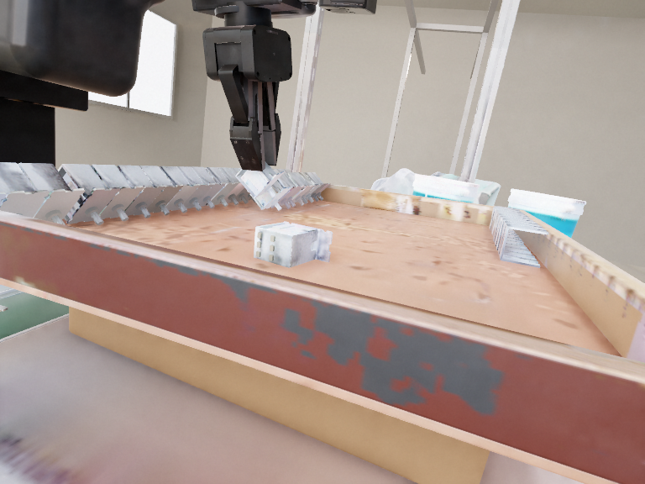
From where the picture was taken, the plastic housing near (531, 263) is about 31.7 cm away.
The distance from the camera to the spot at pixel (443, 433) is 10.7 cm.
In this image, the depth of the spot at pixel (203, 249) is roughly 25.5 cm.
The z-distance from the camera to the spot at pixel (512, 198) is 67.7 cm.
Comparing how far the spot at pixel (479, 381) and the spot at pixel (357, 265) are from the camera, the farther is the spot at pixel (357, 265).
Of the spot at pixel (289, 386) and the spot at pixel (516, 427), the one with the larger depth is the spot at pixel (289, 386).
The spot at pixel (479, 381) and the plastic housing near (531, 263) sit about 25.7 cm from each other.
